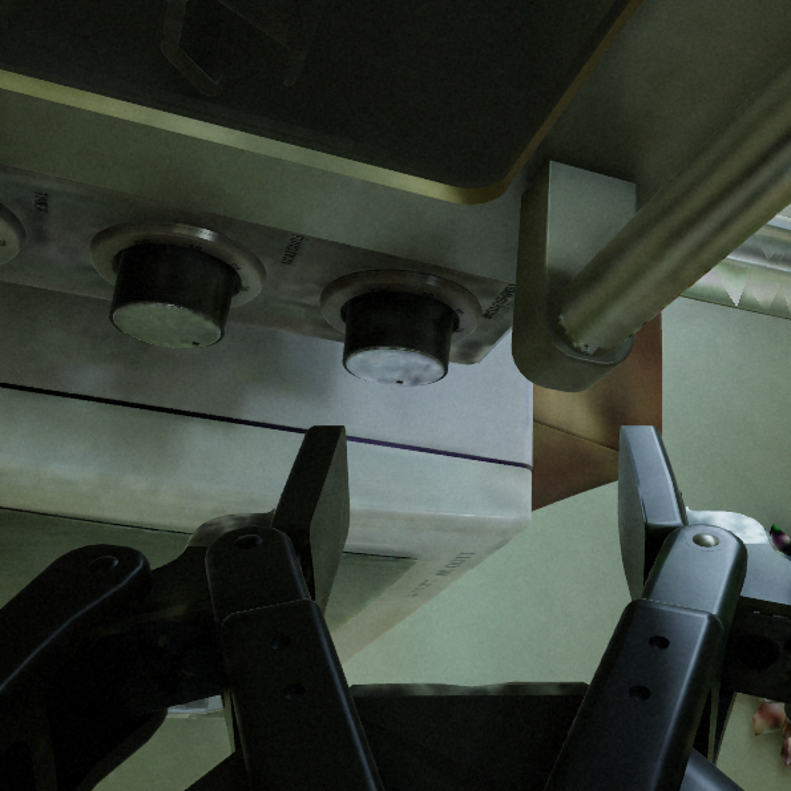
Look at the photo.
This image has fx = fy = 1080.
Measure the gap from the fingertips to the point at (146, 289).

About 11.1 centimetres

left or right of the gripper, the point at (544, 406)?

Right

Say whether the point at (368, 335) is left of the gripper.

Yes

